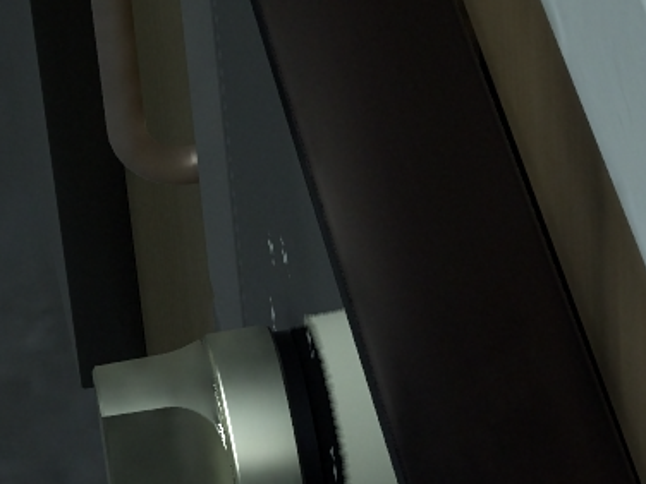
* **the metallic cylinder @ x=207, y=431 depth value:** 55.1 cm
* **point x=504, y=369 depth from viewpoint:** 48.2 cm
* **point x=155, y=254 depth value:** 127.6 cm
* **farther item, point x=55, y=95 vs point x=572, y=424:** Point x=55, y=95
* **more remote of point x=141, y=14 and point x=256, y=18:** Point x=141, y=14
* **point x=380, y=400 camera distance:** 47.9 cm
